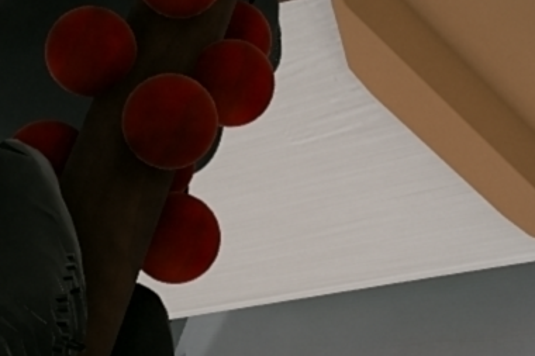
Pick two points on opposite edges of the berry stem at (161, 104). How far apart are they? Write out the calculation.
Actual size: about 1.9 cm
Opposite edges: (46, 64), (230, 128)
Size in the image = sqrt((230 - 46)^2 + (128 - 64)^2) = 195 px
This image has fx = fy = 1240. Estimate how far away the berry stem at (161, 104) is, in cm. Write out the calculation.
Distance = focal length * actual size / size in the image = 1240 * 1.9 / 195 = 12.1 cm
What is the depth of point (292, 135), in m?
0.789
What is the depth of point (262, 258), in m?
0.941
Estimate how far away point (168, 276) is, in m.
0.118
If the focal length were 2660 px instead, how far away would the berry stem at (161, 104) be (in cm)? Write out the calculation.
Distance = focal length * actual size / size in the image = 2660 * 1.9 / 195 = 25.9 cm
